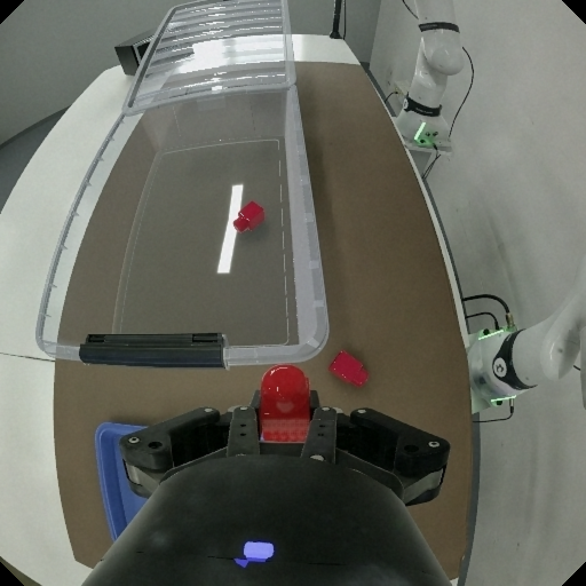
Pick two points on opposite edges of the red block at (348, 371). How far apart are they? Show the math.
Physical size ≈ 3.4 cm
Opposite edges: (343, 379), (357, 360)
Size in pixels = sqrt((357 - 343)^2 + (379 - 360)^2) = 24 px
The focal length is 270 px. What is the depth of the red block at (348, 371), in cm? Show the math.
Depth = focal length * physical size / size in pixels = 270 * 3.4 / 24 = 38.2 cm
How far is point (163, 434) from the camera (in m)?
0.096
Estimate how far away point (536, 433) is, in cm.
64.5
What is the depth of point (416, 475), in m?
0.080
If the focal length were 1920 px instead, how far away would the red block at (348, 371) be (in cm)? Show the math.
Depth = focal length * physical size / size in pixels = 1920 * 3.4 / 24 = 272.0 cm
